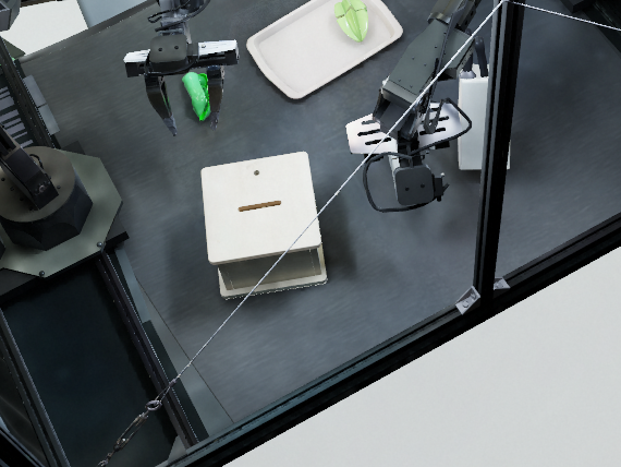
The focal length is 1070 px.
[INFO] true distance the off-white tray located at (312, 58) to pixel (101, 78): 0.34m
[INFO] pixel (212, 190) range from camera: 1.46m
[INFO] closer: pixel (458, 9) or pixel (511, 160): pixel (458, 9)
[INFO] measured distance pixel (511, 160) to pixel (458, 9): 0.32m
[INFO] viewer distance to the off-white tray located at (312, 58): 1.68m
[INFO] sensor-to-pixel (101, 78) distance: 1.71m
